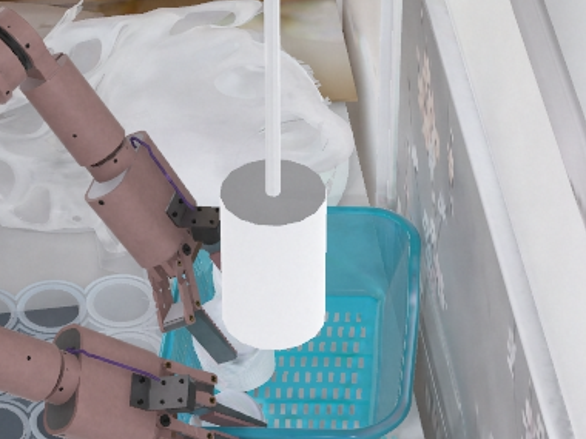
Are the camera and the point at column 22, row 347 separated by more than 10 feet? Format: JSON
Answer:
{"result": false}
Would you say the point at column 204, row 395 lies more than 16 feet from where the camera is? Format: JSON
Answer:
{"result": false}
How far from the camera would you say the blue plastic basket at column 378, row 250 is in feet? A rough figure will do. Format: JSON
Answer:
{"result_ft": 8}
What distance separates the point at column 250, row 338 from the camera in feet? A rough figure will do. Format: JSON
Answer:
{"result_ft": 4}
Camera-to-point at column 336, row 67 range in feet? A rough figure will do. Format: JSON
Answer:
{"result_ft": 9}
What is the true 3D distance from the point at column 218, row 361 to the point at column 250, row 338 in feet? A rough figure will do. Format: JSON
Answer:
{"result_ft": 4}
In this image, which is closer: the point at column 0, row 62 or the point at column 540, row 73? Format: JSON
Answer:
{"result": "point at column 540, row 73"}
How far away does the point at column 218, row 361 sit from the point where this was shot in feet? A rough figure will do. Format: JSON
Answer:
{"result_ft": 7}
